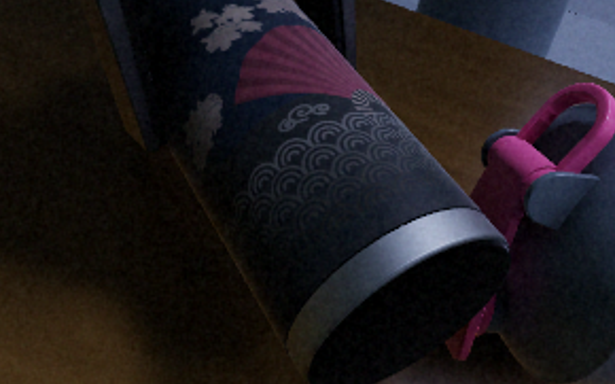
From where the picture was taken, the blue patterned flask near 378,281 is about 4.9 inches away.
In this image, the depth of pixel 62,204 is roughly 9.8 inches.
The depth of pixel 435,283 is 5.2 inches.
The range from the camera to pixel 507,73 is 13.6 inches.
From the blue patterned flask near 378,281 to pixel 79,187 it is 6.9 inches.
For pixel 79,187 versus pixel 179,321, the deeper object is pixel 79,187.
